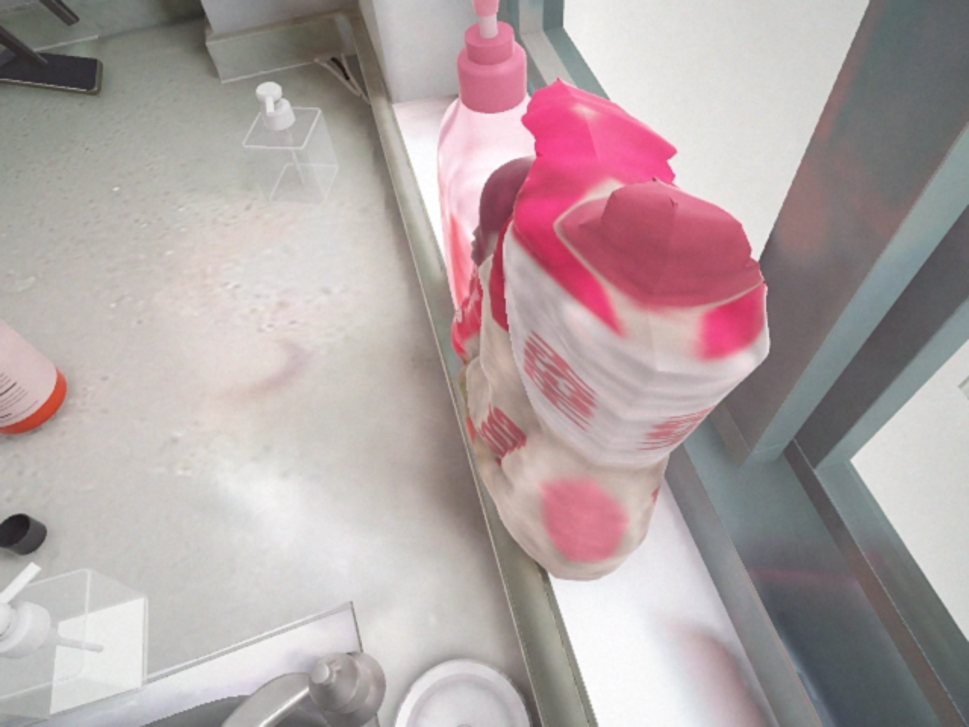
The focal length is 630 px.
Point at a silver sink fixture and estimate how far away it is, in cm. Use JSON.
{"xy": [348, 688], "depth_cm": 36.3}
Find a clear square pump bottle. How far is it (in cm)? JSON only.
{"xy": [52, 686], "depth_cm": 35.4}
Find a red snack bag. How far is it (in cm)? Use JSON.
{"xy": [557, 318], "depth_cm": 23.0}
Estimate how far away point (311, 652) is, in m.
0.418
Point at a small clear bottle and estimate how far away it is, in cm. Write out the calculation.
Position in the image: (302, 179)
Endpoints: (247, 156), (335, 156)
Span in pixels = 335 - 247 = 88 px
Physical span ≈ 9.2 cm
Depth = focal length · physical span / span in pixels = 630 · 9.2 / 88 = 65.9 cm
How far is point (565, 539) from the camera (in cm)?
33.7
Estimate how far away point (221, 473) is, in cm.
49.6
